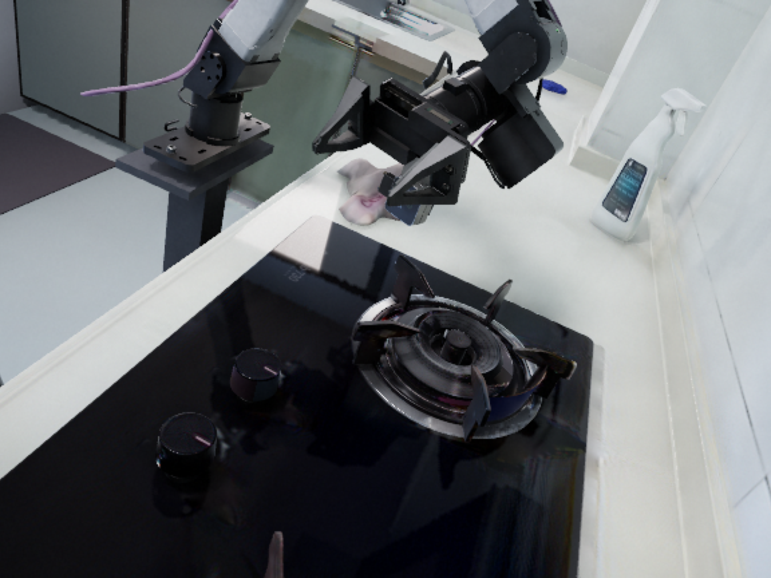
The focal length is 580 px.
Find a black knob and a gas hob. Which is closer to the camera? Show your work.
Black knob: pixel (197, 440), depth: about 41.3 cm
Gas hob: pixel (498, 410), depth: about 55.8 cm
Comparison: 41.3 < 55.8
Closer: black knob
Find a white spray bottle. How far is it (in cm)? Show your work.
Pixel: (625, 182)
Endpoints: (607, 233), (671, 107)
Size in the image = sqrt((671 - 607)^2 + (233 - 107)^2) = 141 px
True size: about 23.9 cm
Distance from the camera = focal length * true size / size in the image = 580 * 23.9 / 141 = 98.3 cm
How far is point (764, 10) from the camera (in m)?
1.116
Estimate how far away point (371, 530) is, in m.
0.446
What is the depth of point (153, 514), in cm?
40.2
